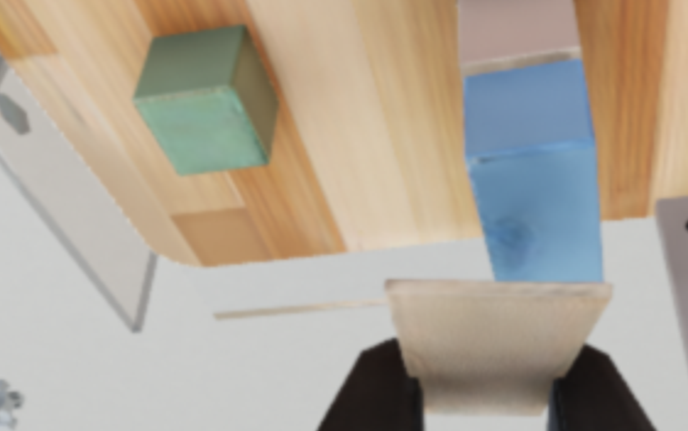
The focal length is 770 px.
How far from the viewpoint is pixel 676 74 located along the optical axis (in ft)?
0.783

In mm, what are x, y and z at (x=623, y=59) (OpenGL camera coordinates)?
(87, 48, -237)

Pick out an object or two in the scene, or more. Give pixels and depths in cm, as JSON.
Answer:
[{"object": "green cube", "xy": [189, 77], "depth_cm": 22.9}, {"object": "blue arch block", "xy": [552, 214], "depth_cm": 18.2}, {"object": "natural wood arch block", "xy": [544, 37], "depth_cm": 18.8}]

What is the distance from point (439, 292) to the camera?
3.79 inches

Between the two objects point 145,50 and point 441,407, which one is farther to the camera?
point 145,50

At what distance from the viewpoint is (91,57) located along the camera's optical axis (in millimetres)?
257

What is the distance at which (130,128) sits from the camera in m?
0.277

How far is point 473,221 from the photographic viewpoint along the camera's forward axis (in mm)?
298

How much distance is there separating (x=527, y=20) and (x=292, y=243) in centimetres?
15.2

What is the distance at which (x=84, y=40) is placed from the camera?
252 millimetres

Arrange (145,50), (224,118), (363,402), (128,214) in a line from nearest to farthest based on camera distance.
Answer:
(363,402), (224,118), (145,50), (128,214)

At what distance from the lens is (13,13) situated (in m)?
0.248

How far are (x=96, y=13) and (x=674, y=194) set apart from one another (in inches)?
7.93

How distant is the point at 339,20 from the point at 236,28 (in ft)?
0.097

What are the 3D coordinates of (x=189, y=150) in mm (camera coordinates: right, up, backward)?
(-44, 18, -241)

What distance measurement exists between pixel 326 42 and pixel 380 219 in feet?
0.264

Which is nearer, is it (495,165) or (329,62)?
(495,165)

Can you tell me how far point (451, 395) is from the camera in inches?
6.05
